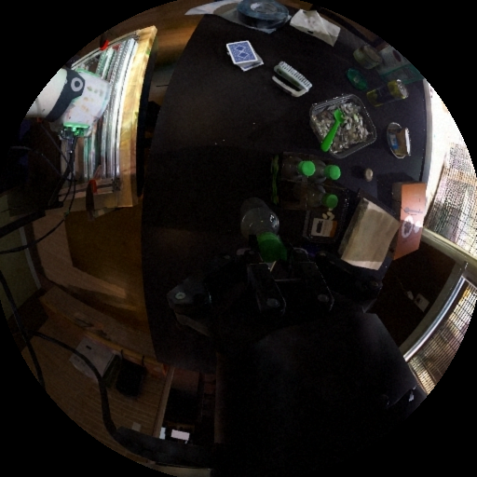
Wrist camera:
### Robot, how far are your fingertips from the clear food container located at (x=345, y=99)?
The fingertips are 44.1 centimetres from the clear food container located at (x=345, y=99).

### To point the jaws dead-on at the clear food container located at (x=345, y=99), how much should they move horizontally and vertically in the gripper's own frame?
The sideways and vertical offset from the gripper's axis to the clear food container located at (x=345, y=99) is 24.3 centimetres to the right and 29.1 centimetres up.

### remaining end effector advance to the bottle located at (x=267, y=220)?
3.2 centimetres more.

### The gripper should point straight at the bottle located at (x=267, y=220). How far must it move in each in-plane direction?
That's 0.6 centimetres to the right and 1.4 centimetres up.

